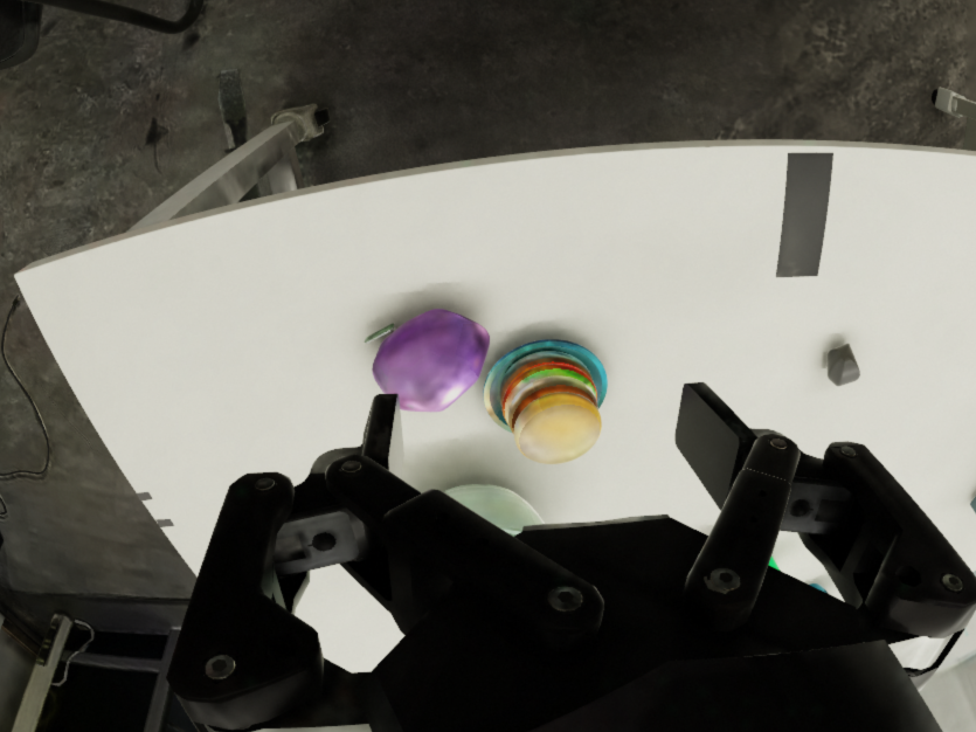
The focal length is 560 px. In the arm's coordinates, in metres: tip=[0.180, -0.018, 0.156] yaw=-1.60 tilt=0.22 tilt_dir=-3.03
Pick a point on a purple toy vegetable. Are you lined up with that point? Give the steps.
Purple toy vegetable: at (447, 345)
Spot straight below the gripper: (474, 190)
Offset right in the image ≈ -0.023 m
Offset up in the image ≈ -0.089 m
Image right, in the arm's axes = (cos(yaw), sin(yaw)) = (cos(-1.60), sin(-1.60)) = (-0.029, -1.000)
Image up, in the arm's axes = (-sin(yaw), cos(yaw)) = (1.000, -0.029)
Move = offset right × image right + offset up × image up = -0.023 × (-0.029, -1.000) + (-0.089) × (1.000, -0.029) = (-0.088, 0.026) m
New position = tip + move = (0.180, -0.018) + (-0.088, 0.026) = (0.092, 0.008) m
Length of the move = √((-0.088)² + 0.026²) = 0.092 m
Lined up (within 0.02 m)? 0.092 ≥ 0.02, so no
